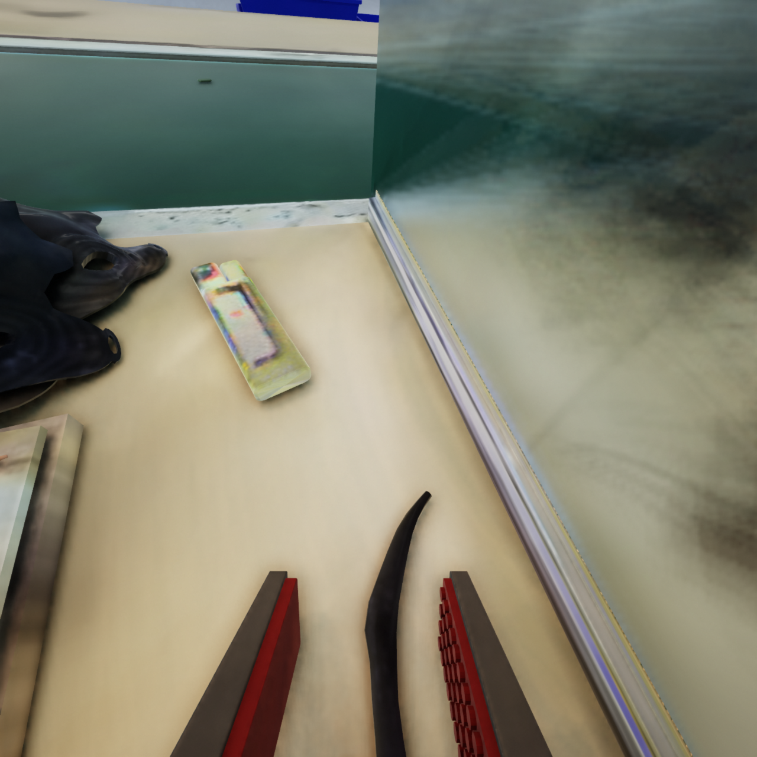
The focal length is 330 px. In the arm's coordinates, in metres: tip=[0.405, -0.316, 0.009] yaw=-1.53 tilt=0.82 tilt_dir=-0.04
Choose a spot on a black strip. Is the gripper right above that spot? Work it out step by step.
Black strip: at (382, 606)
Going straight down, the gripper lands at: (364, 615)
Gap right in the image: about 0.005 m
Gap up in the image: about 0.003 m
Image right, in the arm's axes = (cos(yaw), sin(yaw)) = (cos(-1.53), sin(-1.53)) = (0.041, -0.999)
Image up, in the arm's axes = (-sin(yaw), cos(yaw)) = (0.999, 0.041)
Move = gap right * image right + gap up * image up = 0.005 * (0.041, -0.999) + 0.003 * (0.999, 0.041) = (0.003, -0.005) m
Goal = tip + move = (0.405, -0.316) + (0.003, -0.005) = (0.408, -0.321) m
Distance to move = sqrt(0.003^2 + (-0.005)^2) = 0.006 m
Lined up (within 0.02 m)? 0.006 < 0.02, so yes
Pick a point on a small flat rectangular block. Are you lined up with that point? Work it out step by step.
Small flat rectangular block: at (229, 291)
Going straight down, the gripper lands at: (364, 615)
Gap right in the image: about -0.072 m
Gap up in the image: about 0.132 m
Image right, in the arm's axes = (cos(yaw), sin(yaw)) = (cos(-1.53), sin(-1.53)) = (0.041, -0.999)
Image up, in the arm's axes = (-sin(yaw), cos(yaw)) = (0.999, 0.041)
Move = gap right * image right + gap up * image up = -0.072 * (0.041, -0.999) + 0.132 * (0.999, 0.041) = (0.129, 0.077) m
Goal = tip + move = (0.405, -0.316) + (0.129, 0.077) = (0.534, -0.239) m
Distance to move = sqrt(0.129^2 + 0.077^2) = 0.150 m
Lined up (within 0.02 m)? 0.150 >= 0.02, so no
